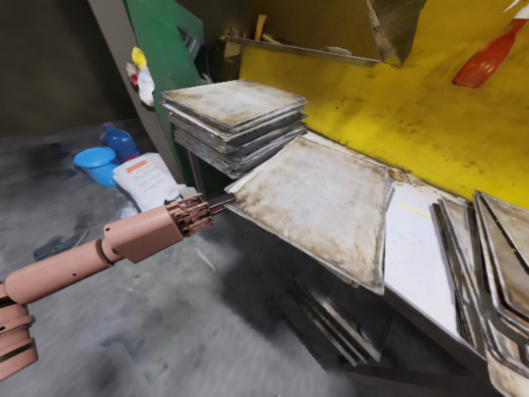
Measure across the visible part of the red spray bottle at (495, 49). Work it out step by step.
Physical size ≈ 6.5 cm
Endpoints: (488, 41), (505, 59)
Apparent size = √((505 - 488)² + (59 - 41)²) = 25 px
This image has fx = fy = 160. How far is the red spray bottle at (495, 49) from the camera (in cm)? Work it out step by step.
Distance = focal length · physical size / apparent size = 160 · 6.5 / 25 = 41.6 cm
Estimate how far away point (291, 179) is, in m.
0.410
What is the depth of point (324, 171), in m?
0.451
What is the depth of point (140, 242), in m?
0.244
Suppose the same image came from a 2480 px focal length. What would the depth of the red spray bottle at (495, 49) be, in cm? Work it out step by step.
Distance = focal length · physical size / apparent size = 2480 · 6.5 / 25 = 644.8 cm
